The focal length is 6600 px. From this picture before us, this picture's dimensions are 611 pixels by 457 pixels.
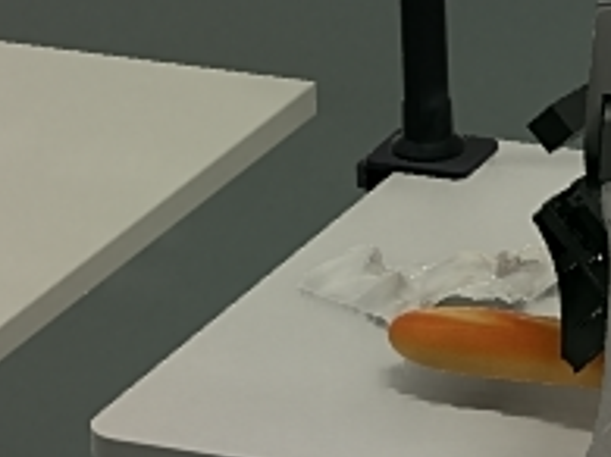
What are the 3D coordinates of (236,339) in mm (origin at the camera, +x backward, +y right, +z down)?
(-4652, -49, 78)

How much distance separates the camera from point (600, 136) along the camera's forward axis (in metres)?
4.10

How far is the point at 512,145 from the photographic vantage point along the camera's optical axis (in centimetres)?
497.8

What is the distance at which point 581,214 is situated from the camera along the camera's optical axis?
14.504 ft

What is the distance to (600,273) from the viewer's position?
14.512 ft

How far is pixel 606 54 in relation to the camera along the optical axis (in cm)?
411.8

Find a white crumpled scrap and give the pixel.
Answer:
[374, 292]

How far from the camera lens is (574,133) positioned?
4400 mm

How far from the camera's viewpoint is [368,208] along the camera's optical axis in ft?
15.99

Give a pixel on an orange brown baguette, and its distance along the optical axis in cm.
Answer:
(459,327), 451.0 cm

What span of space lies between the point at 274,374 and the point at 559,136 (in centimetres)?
31.4

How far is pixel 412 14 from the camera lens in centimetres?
490.2

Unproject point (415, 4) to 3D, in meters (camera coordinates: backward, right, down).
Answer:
(-4.898, 0.081, -0.166)
